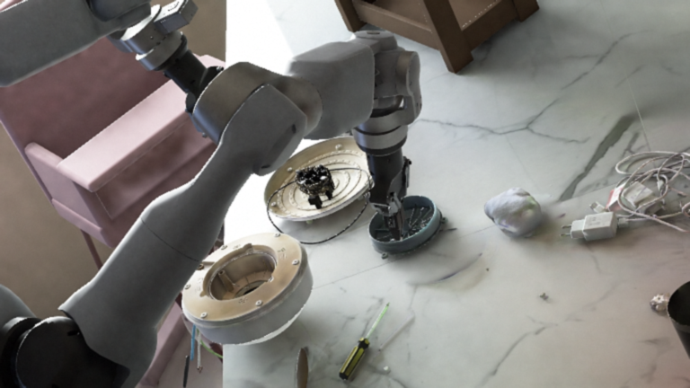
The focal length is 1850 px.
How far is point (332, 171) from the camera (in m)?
2.924
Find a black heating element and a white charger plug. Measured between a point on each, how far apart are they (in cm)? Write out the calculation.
Black heating element: at (323, 180), depth ≈ 283.5 cm
White charger plug: at (580, 230), depth ≈ 254.2 cm
Offset across the image ≈ 36.3 cm
Depth offset = 283.5 - 254.2 = 29.3 cm
Distance = sqrt(offset across the image^2 + depth offset^2) = sqrt(36.3^2 + 29.3^2) = 46.6 cm
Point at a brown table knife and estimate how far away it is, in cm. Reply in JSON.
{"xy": [300, 365], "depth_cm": 257.4}
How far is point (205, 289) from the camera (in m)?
2.641
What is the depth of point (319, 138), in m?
2.212
